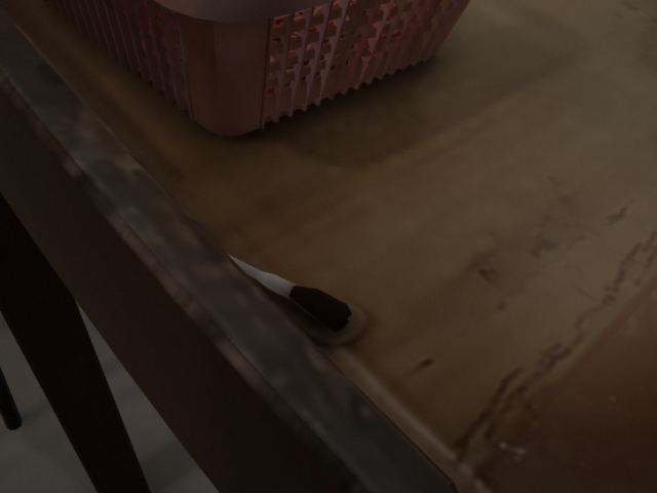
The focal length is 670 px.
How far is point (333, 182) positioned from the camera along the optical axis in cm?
21.6

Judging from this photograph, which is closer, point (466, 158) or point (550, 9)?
point (466, 158)

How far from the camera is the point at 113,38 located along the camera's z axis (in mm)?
246

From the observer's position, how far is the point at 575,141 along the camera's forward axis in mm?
250

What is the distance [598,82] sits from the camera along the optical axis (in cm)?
28.3

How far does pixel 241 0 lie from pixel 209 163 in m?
0.065

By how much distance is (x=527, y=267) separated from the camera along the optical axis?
19.9 cm

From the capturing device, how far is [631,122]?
10.38 inches

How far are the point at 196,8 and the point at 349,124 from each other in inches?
3.48

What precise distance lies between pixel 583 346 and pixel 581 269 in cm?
3.0

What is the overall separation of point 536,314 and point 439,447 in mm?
53

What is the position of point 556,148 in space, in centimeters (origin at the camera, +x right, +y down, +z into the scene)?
(8.4, -3.6, 24.5)

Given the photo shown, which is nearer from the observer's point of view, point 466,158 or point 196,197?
point 196,197

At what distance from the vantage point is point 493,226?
0.210 meters

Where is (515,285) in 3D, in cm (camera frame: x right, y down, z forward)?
(5.4, 1.1, 19.3)

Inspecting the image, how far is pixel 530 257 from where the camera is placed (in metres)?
0.202

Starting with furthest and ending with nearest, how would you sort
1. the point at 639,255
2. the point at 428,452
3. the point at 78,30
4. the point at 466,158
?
1. the point at 78,30
2. the point at 466,158
3. the point at 639,255
4. the point at 428,452
